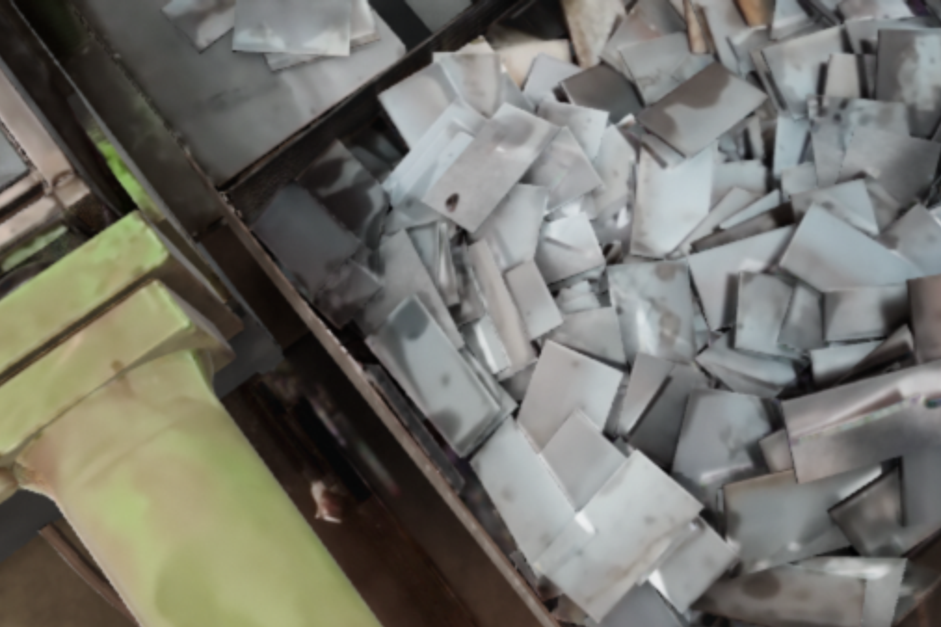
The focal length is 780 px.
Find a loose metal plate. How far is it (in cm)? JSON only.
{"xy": [703, 99], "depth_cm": 69.9}
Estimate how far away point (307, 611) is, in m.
0.46
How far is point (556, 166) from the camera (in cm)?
66.6
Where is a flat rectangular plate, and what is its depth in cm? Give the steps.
Pixel: (512, 493)
Endpoints: (498, 512), (553, 479)
Size in pixels = √((553 - 498)² + (512 - 479)²) = 64 px
Real size ≈ 5.0 cm
Depth = focal length × real size / size in pixels = 780 × 5.0 / 64 = 60.9 cm
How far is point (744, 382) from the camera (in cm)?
56.3
